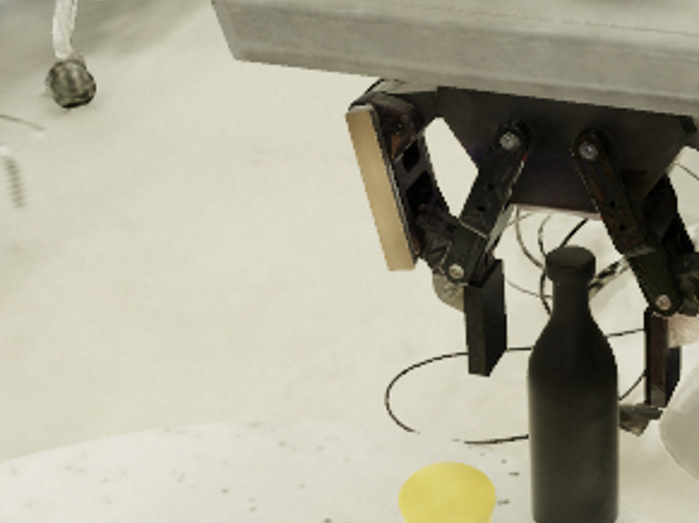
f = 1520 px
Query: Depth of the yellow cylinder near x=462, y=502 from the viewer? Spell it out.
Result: nineteen inches
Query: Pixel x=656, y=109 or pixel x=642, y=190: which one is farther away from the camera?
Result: pixel x=642, y=190
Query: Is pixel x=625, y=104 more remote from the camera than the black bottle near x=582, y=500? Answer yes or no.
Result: no
